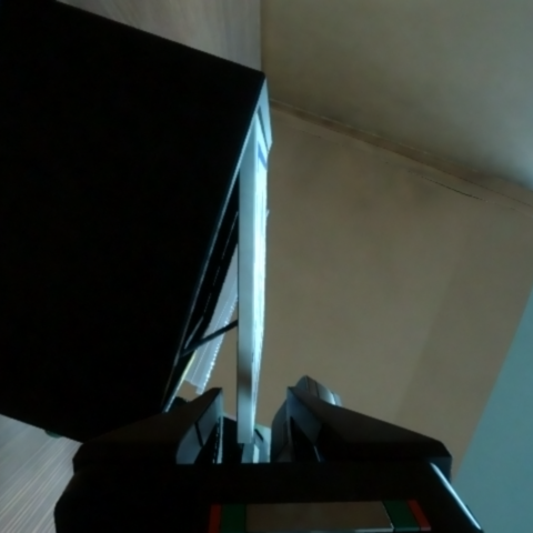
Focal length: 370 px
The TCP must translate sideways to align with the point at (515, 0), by 25 cm right.
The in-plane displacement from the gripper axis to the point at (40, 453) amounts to 16 cm left and 11 cm down.
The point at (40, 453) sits 23 cm from the gripper's fingertips.
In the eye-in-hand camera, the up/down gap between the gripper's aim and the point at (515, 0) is 27 cm up.
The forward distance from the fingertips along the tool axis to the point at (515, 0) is 26 cm.
